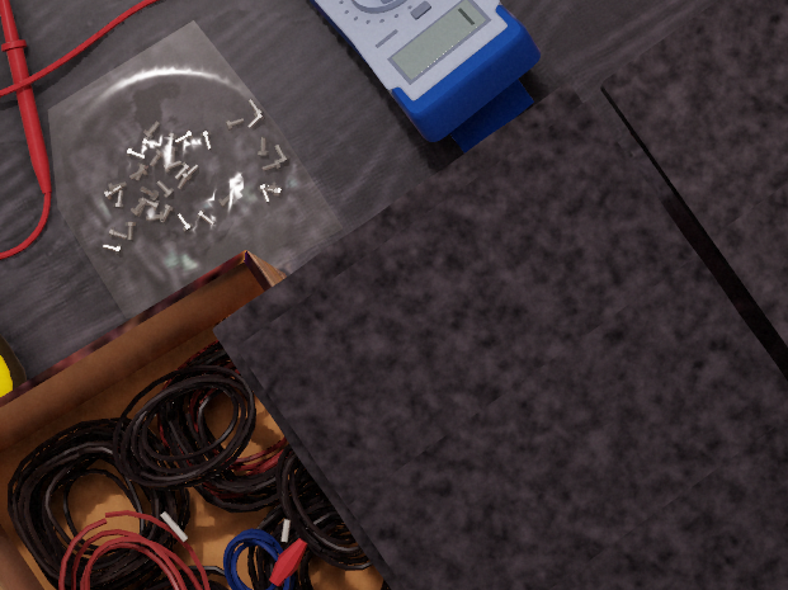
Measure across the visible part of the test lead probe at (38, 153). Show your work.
Real size ≈ 5.4 cm
Edges: (23, 87), (47, 192)
Size in pixels = √((47 - 23)² + (192 - 87)²) = 108 px
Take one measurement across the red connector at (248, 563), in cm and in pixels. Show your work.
Real size ≈ 3.7 cm
Edges: (223, 556), (295, 578)
Size in pixels = √((295 - 223)² + (578 - 556)²) = 75 px
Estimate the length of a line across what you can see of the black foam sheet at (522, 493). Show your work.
Real size ≈ 19.1 cm
Edges: (399, 581), (752, 331)
Size in pixels = √((752 - 399)² + (581 - 331)²) = 433 px
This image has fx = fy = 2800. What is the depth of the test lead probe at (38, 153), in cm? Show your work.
Depth = focal length × real size / size in pixels = 2800 × 5.4 / 108 = 140.0 cm
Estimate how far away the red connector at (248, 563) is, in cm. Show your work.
Depth = focal length × real size / size in pixels = 2800 × 3.7 / 75 = 138.1 cm
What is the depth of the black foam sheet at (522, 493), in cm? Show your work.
Depth = focal length × real size / size in pixels = 2800 × 19.1 / 433 = 123.5 cm
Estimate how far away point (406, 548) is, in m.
1.237
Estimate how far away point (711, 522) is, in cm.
124.0
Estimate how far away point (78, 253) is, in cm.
141.8
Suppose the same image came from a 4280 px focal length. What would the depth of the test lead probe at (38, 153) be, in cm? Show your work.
Depth = focal length × real size / size in pixels = 4280 × 5.4 / 108 = 214.0 cm
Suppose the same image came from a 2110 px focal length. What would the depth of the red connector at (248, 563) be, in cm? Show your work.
Depth = focal length × real size / size in pixels = 2110 × 3.7 / 75 = 104.1 cm
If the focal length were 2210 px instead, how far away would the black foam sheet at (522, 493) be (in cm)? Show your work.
Depth = focal length × real size / size in pixels = 2210 × 19.1 / 433 = 97.5 cm
